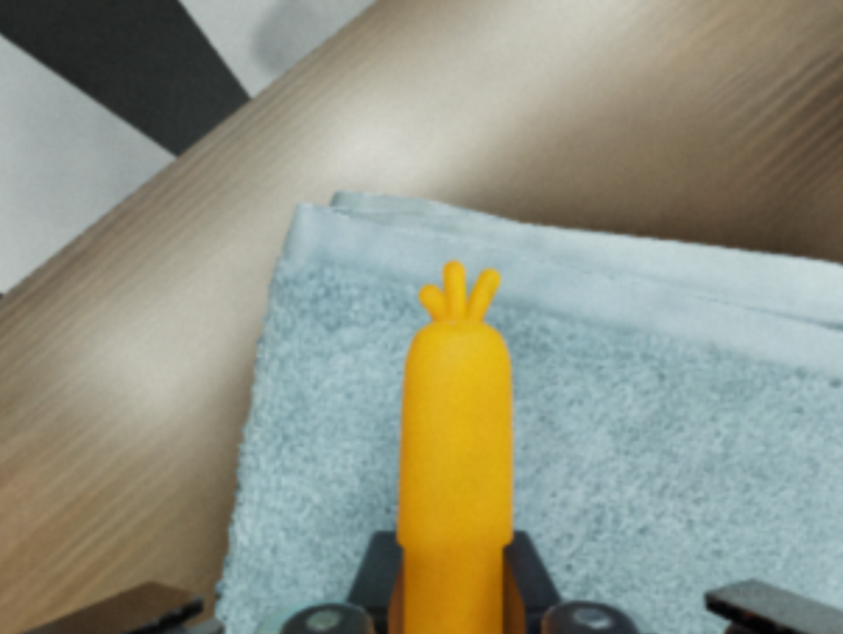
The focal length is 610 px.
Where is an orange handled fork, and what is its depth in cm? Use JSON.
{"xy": [448, 565], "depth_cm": 10.5}
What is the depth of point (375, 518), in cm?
15.1
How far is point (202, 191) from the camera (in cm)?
18.2
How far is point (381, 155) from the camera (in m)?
0.185
